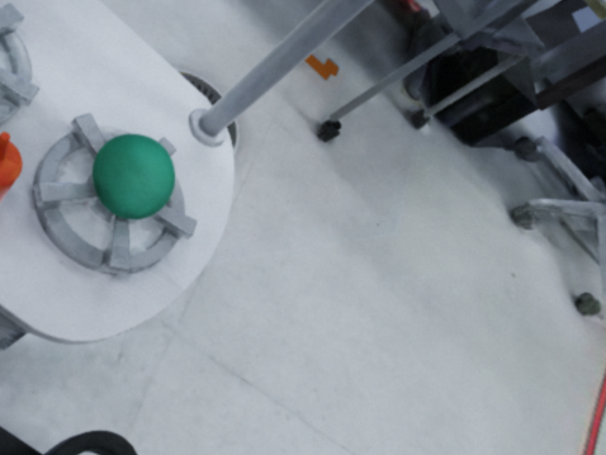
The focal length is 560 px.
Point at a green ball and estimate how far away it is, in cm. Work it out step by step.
Pixel: (128, 173)
Edge pixels: (133, 133), (133, 220)
Apparent size = 220 - 133 = 87 px
Physical size ≈ 6.8 cm
Depth = focal length × physical size / apparent size = 560 × 6.8 / 87 = 43.8 cm
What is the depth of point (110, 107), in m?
0.52
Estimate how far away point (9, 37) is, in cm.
47.5
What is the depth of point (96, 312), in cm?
42.9
